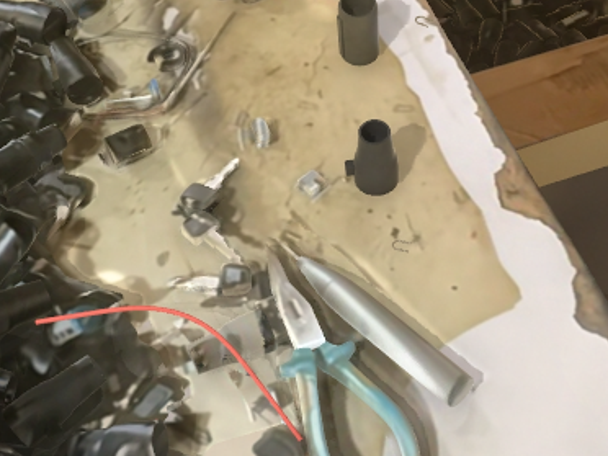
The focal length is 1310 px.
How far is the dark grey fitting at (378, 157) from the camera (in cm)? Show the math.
Actual span ≈ 2.3 cm
Edges: (355, 157), (397, 157)
Apparent span = 397 − 355 = 42 px
Distance from the camera = focal length × actual span / apparent span = 1310 × 2.3 / 42 = 71.7 cm
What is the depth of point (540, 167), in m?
1.303
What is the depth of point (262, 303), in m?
0.698
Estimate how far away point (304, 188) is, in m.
0.743
